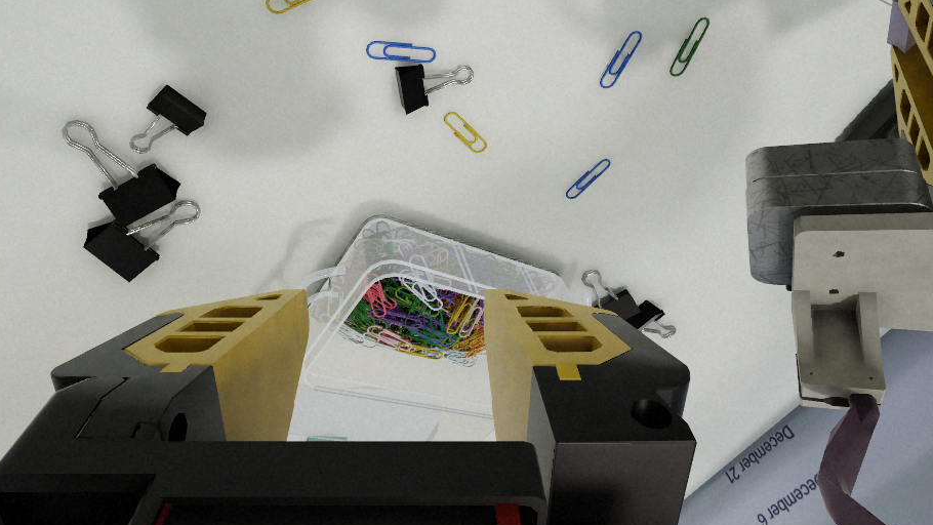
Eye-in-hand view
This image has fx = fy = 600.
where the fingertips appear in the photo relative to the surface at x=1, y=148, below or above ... below
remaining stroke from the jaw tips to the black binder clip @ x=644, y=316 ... 7.7 inches
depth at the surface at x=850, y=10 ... 11.3 inches
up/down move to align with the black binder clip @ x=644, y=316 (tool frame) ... down by 5.7 inches
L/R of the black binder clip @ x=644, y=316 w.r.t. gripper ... right
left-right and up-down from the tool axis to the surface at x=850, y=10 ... right by 8.3 inches, up by 2.3 inches
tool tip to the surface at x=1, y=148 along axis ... 3.7 inches
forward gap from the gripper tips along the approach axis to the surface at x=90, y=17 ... 3.6 inches
